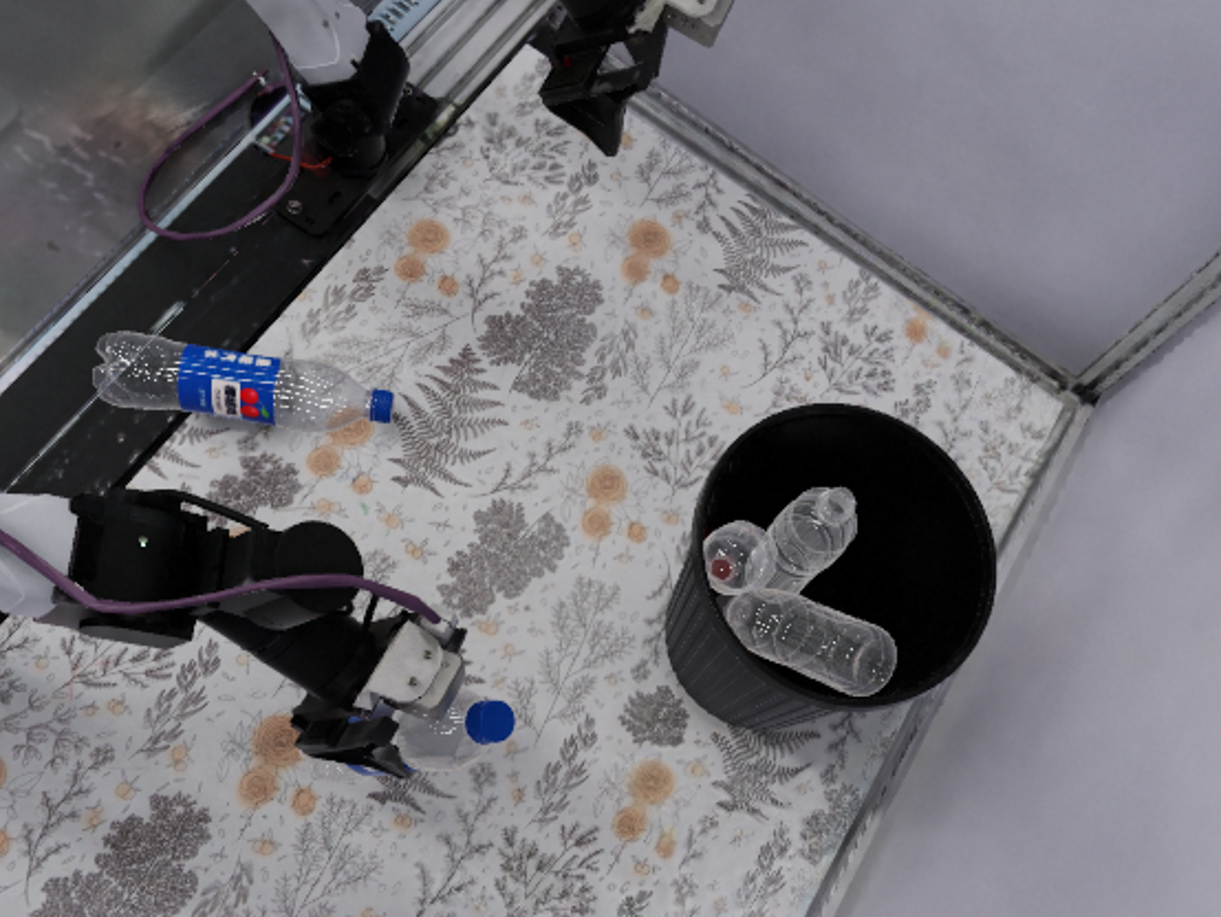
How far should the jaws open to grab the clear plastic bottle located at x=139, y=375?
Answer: About 5.8 centimeters.
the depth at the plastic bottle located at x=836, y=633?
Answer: About 93.0 centimeters.
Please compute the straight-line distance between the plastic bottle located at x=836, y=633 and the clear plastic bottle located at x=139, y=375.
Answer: About 61.9 centimeters.
